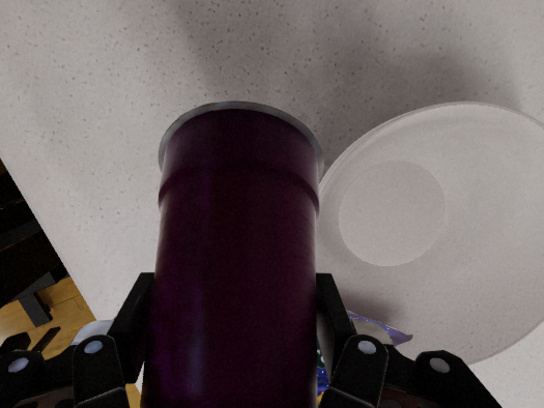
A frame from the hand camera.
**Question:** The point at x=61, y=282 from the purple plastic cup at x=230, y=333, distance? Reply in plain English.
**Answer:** Roughly 138.0 centimetres in a straight line.

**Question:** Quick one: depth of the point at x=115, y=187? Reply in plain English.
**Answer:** I'd say 29.5 centimetres.

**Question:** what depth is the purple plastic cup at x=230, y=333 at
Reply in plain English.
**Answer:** That's 9.8 centimetres.

